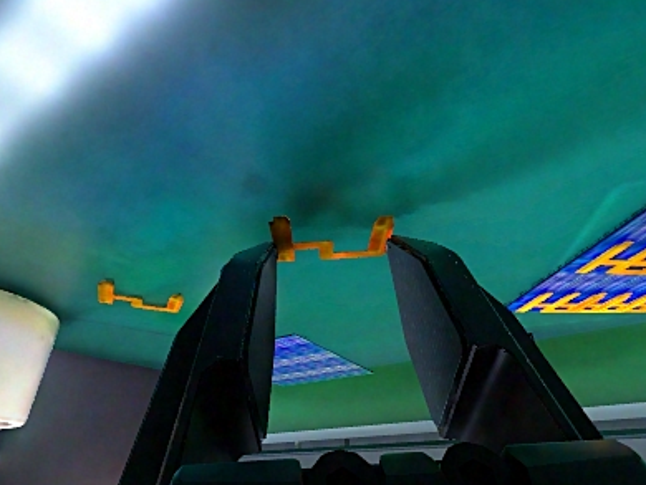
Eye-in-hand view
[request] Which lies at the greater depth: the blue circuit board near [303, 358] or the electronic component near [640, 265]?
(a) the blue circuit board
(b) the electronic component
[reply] a
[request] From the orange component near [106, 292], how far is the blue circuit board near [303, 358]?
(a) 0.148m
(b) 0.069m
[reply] a
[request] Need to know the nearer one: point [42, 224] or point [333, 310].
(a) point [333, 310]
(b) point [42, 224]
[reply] b
